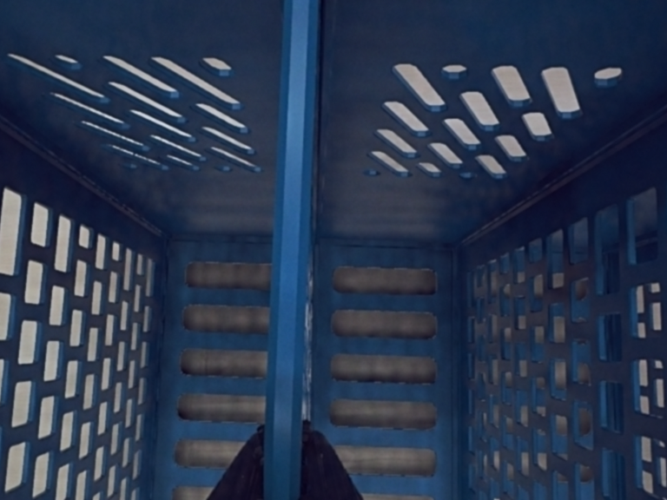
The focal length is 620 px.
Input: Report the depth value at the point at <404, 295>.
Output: 13.4 in
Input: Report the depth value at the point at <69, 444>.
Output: 13.1 in
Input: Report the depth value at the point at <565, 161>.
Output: 7.5 in
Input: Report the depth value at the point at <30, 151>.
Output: 6.8 in
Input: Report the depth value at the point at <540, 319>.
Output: 8.6 in
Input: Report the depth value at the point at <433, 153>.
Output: 7.3 in
